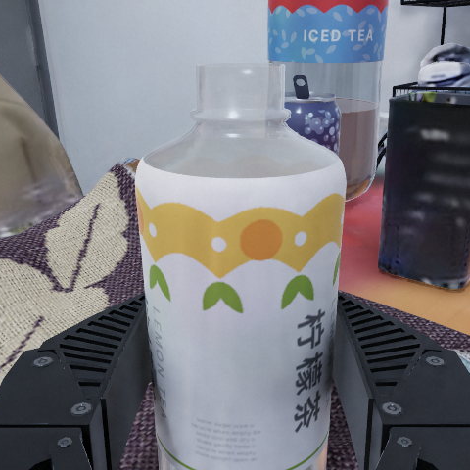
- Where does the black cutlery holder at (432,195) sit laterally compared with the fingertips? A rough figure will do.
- Right: 12 cm.
